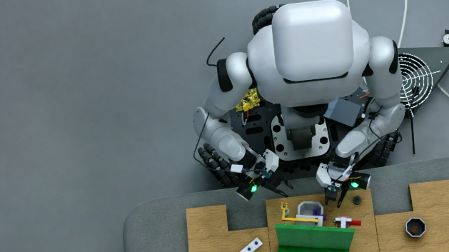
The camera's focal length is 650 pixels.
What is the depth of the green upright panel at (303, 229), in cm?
160.8
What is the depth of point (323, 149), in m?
2.127
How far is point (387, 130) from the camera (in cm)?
169.6
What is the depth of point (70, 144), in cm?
235.2
